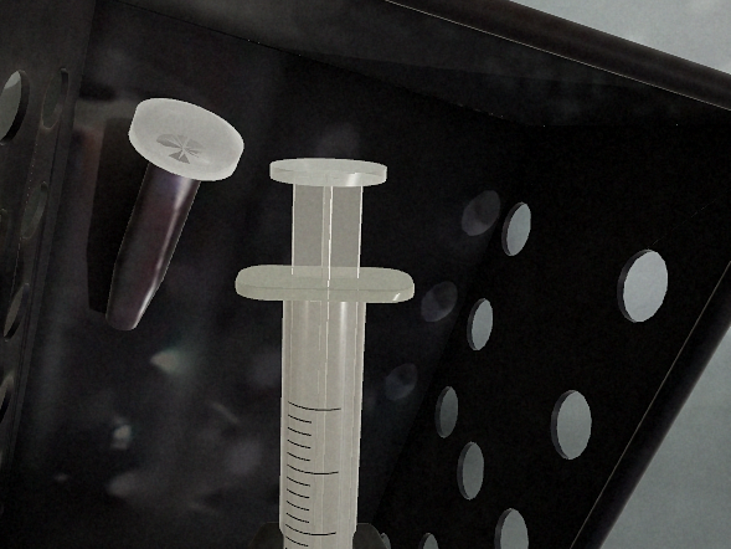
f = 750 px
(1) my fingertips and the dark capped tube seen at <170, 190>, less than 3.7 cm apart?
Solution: No
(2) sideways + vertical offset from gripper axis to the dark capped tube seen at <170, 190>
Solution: 3.2 cm left and 2.9 cm up
